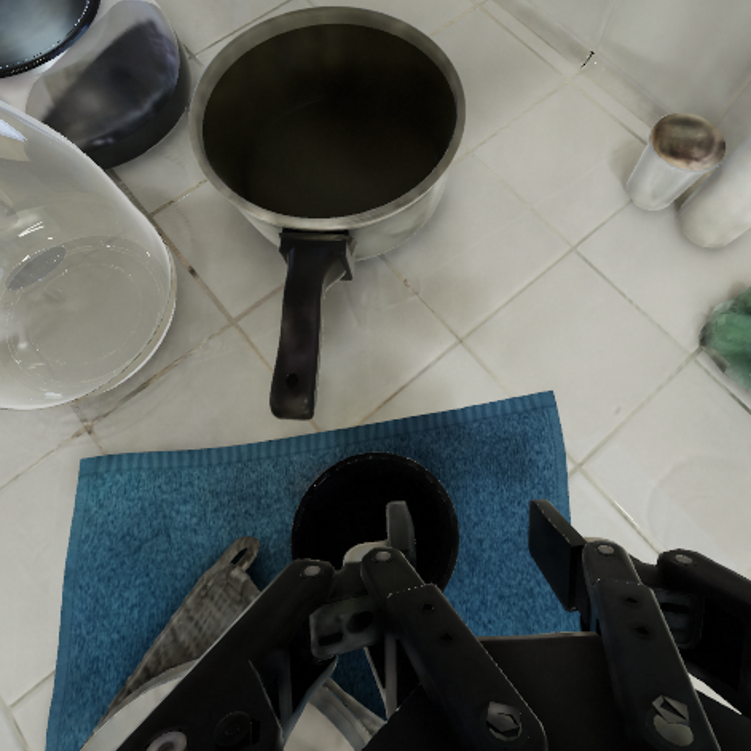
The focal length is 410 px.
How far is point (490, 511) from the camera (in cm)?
25.5
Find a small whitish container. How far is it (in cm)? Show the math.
Pixel: (654, 180)
Edge pixels: (649, 138), (693, 183)
Size in pixels = √((693 - 649)² + (183 - 138)²) = 63 px
True size ≈ 4.3 cm
Distance = focal length · true size / size in pixels = 410 · 4.3 / 63 = 28.0 cm
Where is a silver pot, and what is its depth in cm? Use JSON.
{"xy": [342, 90], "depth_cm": 32.9}
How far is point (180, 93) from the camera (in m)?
0.32
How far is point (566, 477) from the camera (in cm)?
26.1
